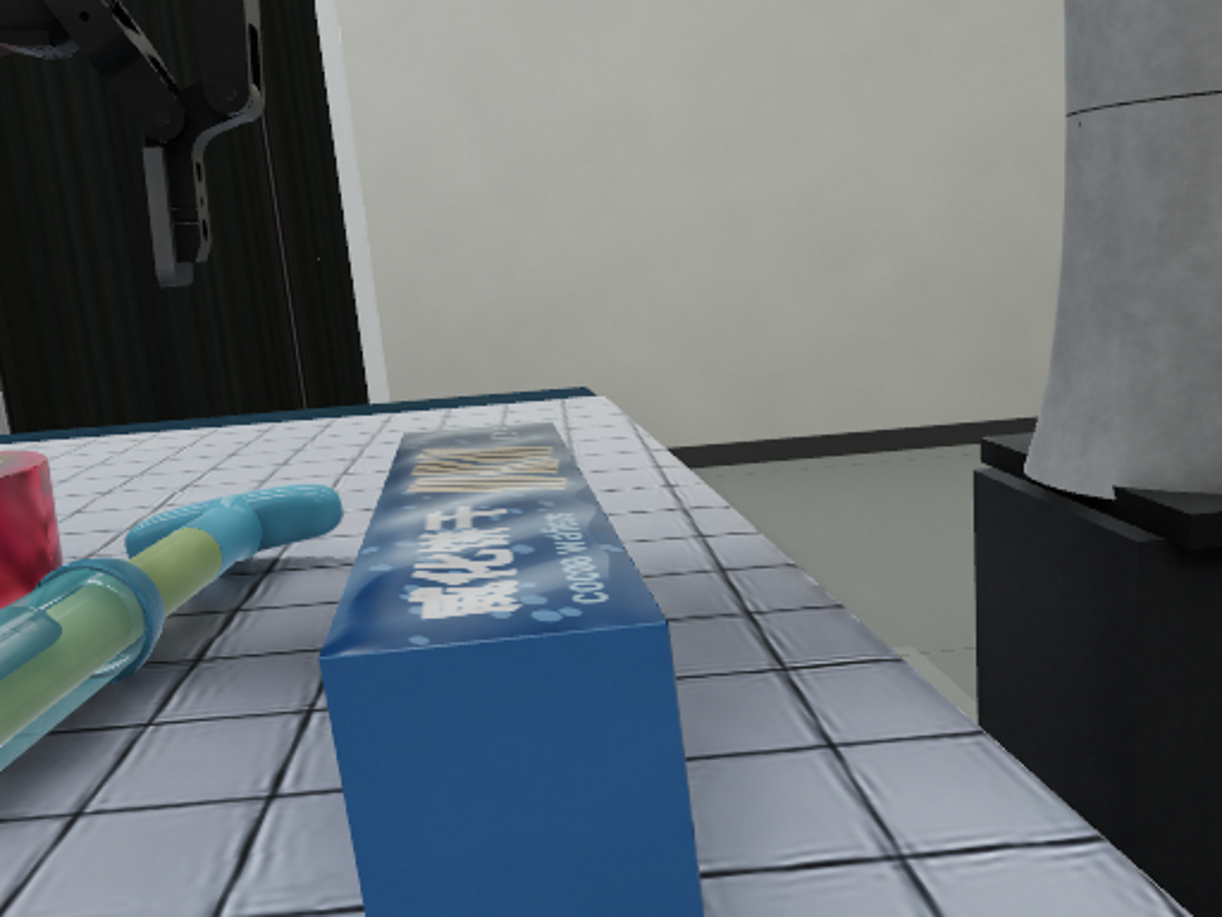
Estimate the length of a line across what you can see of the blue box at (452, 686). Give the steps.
Actual size ≈ 4.8 cm
Edges: (327, 702), (672, 659)
Apparent size = √((672 - 327)² + (702 - 659)²) = 348 px
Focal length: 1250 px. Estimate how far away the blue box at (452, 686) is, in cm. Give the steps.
Depth = focal length · actual size / apparent size = 1250 · 4.8 / 348 = 17.2 cm
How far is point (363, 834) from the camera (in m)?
0.173
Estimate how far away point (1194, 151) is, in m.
0.427
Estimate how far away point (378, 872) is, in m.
0.175
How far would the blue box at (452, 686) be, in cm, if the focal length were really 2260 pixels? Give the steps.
Depth = focal length · actual size / apparent size = 2260 · 4.8 / 348 = 31.2 cm
